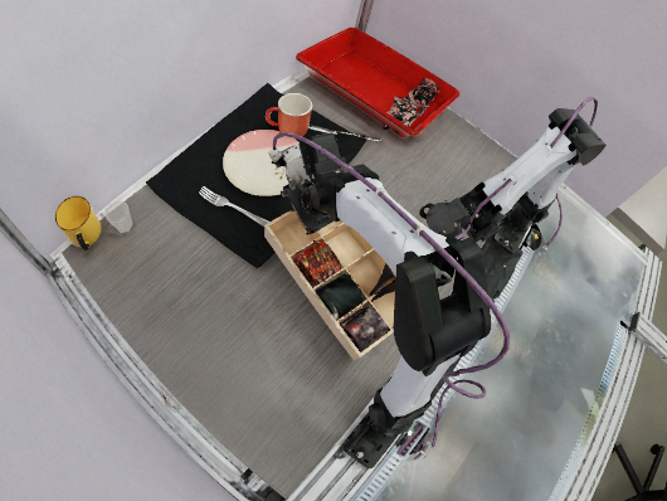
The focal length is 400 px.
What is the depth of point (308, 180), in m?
0.725
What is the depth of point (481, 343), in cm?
83.0
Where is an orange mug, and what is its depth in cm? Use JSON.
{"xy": [295, 123], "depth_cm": 97.5}
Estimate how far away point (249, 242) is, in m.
0.854
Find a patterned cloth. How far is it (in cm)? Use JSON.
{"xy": [405, 112], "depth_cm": 115.0}
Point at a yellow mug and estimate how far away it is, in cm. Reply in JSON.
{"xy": [81, 232], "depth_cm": 71.1}
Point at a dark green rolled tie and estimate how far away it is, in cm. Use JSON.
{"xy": [349, 295], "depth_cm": 72.6}
